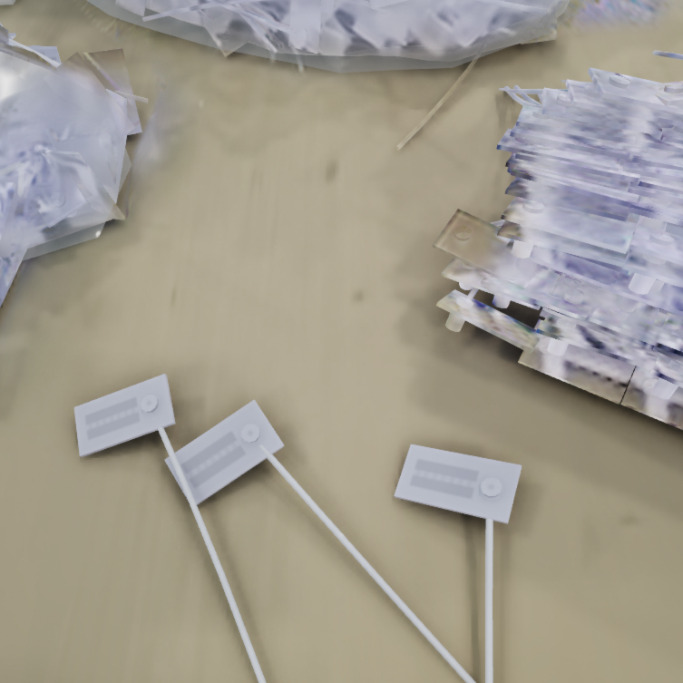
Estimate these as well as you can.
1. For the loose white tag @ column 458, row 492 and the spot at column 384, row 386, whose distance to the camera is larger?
spot at column 384, row 386
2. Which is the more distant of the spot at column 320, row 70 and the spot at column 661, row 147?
spot at column 320, row 70
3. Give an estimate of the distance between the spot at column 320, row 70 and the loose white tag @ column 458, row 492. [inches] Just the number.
11.1
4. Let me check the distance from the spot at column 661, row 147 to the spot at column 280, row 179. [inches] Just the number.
6.8
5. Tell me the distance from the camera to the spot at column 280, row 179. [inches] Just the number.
12.0
